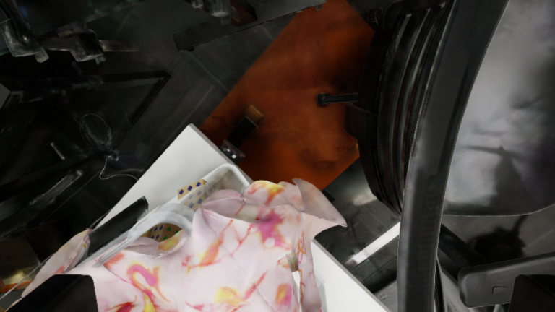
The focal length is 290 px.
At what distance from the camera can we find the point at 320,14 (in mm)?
1156

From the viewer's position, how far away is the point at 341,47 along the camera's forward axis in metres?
1.19

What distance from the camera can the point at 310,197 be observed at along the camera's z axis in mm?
517

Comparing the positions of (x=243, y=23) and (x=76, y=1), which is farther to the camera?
(x=243, y=23)

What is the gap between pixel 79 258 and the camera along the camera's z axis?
0.53 meters

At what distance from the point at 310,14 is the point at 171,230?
0.99 meters

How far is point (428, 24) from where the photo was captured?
0.46 metres

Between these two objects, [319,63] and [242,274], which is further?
[319,63]

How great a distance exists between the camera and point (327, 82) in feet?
4.04

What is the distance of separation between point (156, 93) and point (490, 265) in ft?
4.14

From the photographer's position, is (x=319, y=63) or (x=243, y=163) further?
(x=243, y=163)

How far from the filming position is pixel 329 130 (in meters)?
1.29

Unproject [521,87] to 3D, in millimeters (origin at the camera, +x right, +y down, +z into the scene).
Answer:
(525, -147, 630)

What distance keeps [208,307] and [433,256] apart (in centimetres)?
28.1

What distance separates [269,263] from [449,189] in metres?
0.54

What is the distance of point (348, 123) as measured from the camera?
74.8 centimetres

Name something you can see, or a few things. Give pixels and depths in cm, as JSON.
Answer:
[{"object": "blue diamond patterned box", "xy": [183, 193], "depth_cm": 51.2}, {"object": "translucent plastic bin", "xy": [123, 227], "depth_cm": 43.4}]

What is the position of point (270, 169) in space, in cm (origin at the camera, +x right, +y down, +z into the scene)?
(-3.2, 6.3, 137.0)
